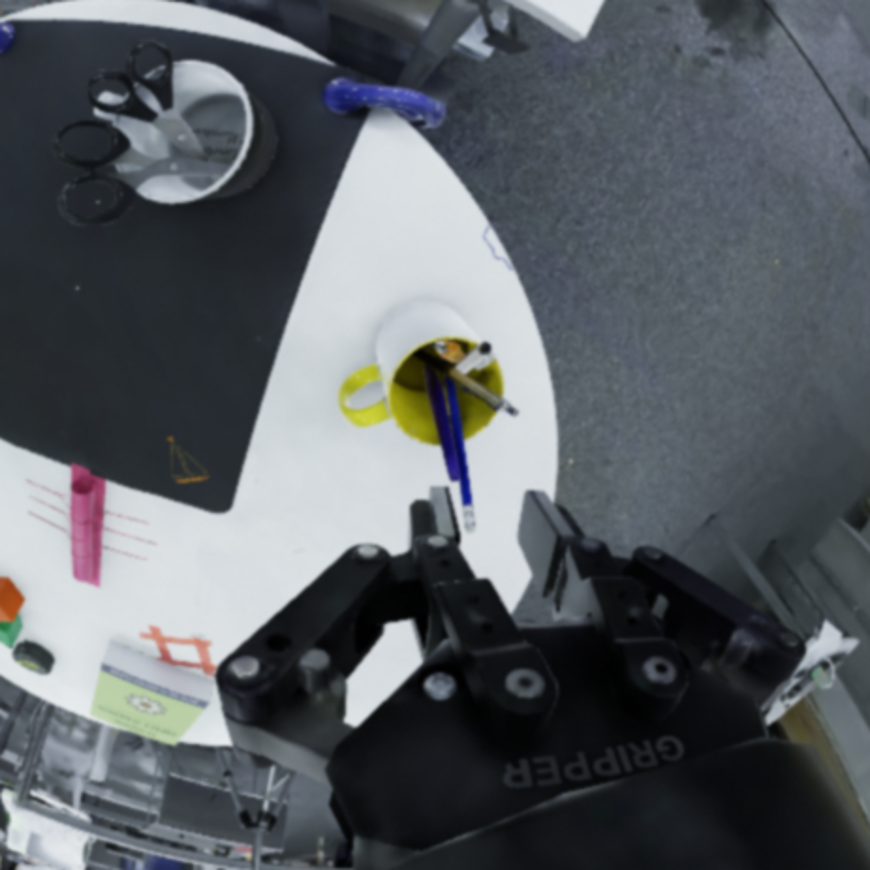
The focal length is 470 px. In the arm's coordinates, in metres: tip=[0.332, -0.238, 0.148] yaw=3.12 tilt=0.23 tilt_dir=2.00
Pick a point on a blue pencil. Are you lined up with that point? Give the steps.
Blue pencil: at (457, 433)
Going straight down, the gripper lands at: (407, 321)
Error right in the image ≈ 0.027 m
Error up in the image ≈ -0.052 m
Image right, in the arm's axes = (cos(yaw), sin(yaw)) = (cos(3.12), sin(3.12)) = (-1.000, 0.022)
Image up, in the arm's axes = (-sin(yaw), cos(yaw)) = (-0.022, -1.000)
Move = error right × image right + error up × image up = 0.027 × (-1.000, 0.022) + (-0.052) × (-0.022, -1.000) = (-0.026, 0.053) m
New position = tip + move = (0.332, -0.238) + (-0.026, 0.053) = (0.306, -0.185) m
Distance to move = √((-0.026)² + 0.053²) = 0.059 m
Lined up (within 0.02 m)? 0.059 ≥ 0.02, so no
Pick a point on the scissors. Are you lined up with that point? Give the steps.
Scissors: at (115, 155)
Going straight down, the gripper lands at: (407, 321)
Error right in the image ≈ -0.183 m
Error up in the image ≈ 0.137 m
Image right, in the arm's axes = (cos(yaw), sin(yaw)) = (cos(3.12), sin(3.12)) = (-1.000, 0.022)
Image up, in the arm's axes = (-sin(yaw), cos(yaw)) = (-0.022, -1.000)
Move = error right × image right + error up × image up = -0.183 × (-1.000, 0.022) + 0.137 × (-0.022, -1.000) = (0.180, -0.141) m
New position = tip + move = (0.332, -0.238) + (0.180, -0.141) = (0.512, -0.379) m
Distance to move = √(0.180² + (-0.141)²) = 0.229 m
Lined up (within 0.02 m)? 0.229 ≥ 0.02, so no
